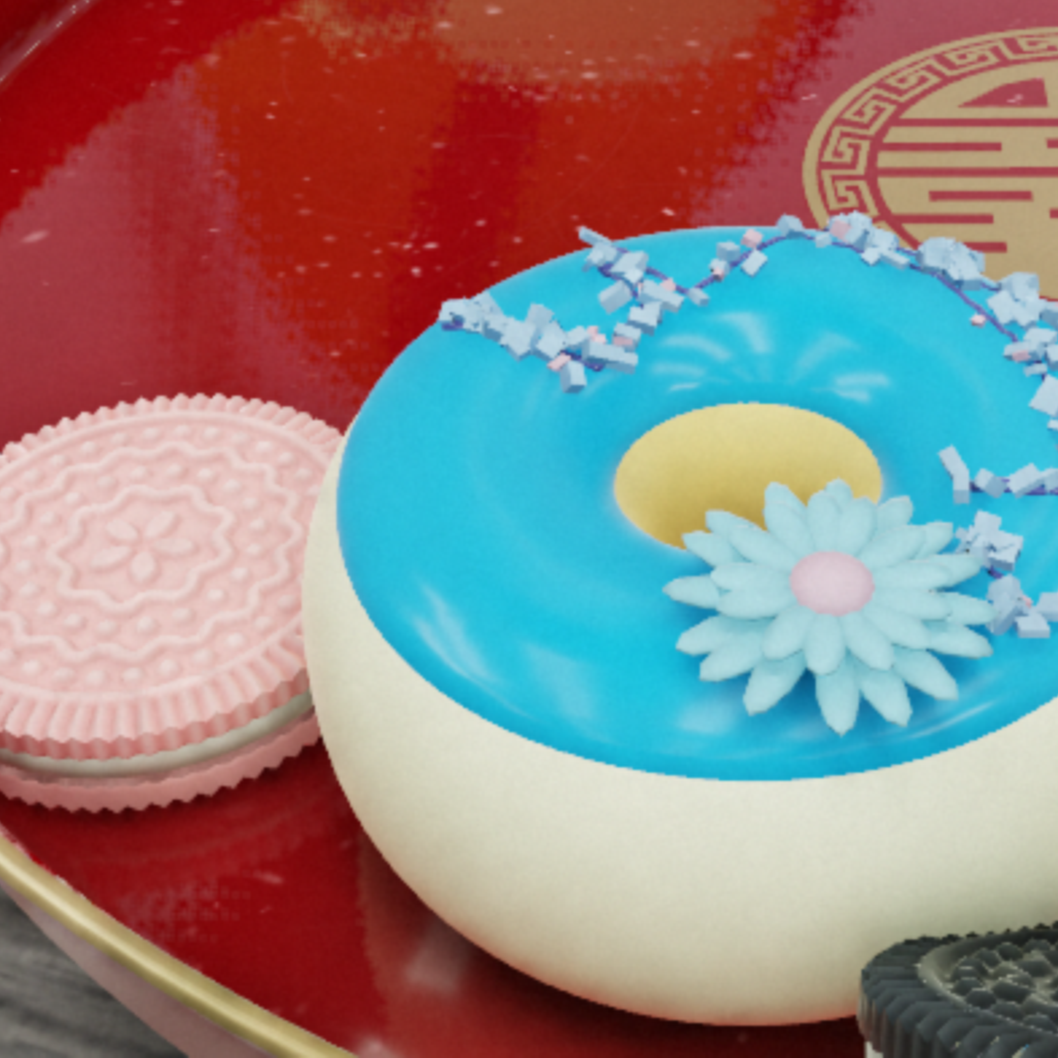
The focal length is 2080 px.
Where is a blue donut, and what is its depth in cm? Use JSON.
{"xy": [932, 534], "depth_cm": 14.0}
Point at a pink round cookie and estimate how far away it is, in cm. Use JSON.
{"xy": [65, 582], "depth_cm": 17.7}
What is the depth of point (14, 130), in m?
0.260
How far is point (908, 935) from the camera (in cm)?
13.7
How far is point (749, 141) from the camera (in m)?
0.251
